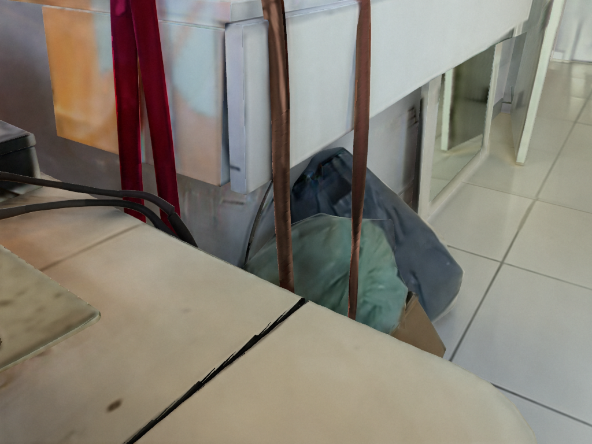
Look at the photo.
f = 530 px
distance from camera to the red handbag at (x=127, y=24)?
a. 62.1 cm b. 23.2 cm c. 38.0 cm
c
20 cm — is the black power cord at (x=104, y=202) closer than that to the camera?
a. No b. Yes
a
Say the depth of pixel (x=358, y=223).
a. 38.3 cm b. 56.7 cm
b
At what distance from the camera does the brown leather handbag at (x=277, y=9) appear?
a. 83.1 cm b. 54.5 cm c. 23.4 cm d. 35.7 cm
d
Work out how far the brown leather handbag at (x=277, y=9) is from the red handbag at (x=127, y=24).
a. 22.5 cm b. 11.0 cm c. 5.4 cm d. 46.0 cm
b
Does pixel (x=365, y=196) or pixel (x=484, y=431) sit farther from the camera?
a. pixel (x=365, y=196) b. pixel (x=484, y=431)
a
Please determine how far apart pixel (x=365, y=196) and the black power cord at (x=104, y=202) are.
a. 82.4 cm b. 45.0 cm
a
